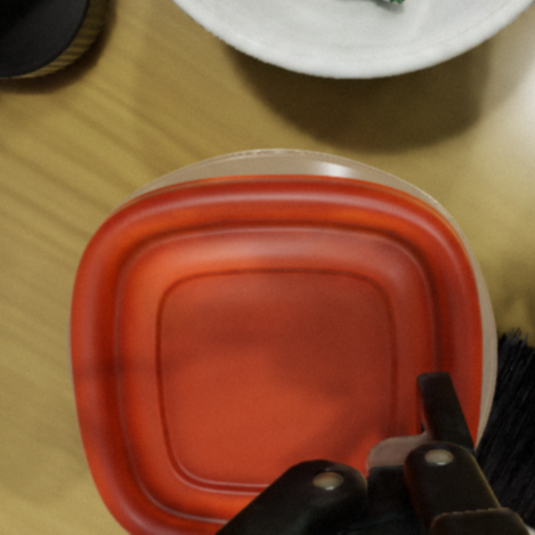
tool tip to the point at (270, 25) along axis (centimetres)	9
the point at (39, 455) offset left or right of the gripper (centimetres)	16 to the left
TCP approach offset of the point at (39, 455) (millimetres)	116
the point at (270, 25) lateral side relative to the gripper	left
